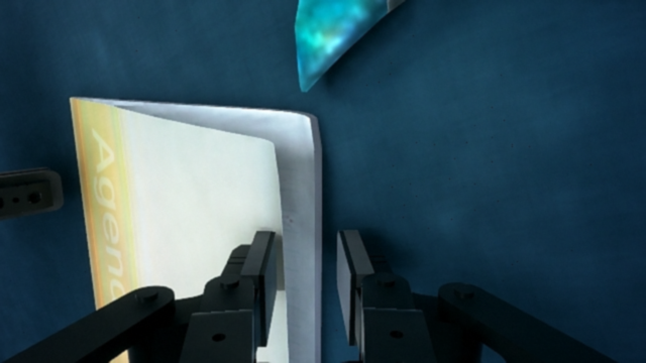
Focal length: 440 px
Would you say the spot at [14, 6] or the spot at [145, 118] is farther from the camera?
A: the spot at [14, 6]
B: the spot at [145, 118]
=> A: the spot at [14, 6]
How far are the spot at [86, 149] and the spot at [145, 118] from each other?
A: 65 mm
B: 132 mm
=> A: 65 mm
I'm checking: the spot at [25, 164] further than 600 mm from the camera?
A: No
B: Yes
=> A: No
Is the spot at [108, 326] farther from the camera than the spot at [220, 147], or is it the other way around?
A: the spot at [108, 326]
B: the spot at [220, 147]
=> B: the spot at [220, 147]
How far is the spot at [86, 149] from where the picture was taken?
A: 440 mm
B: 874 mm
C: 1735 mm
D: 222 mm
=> D: 222 mm
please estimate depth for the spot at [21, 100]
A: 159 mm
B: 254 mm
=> B: 254 mm
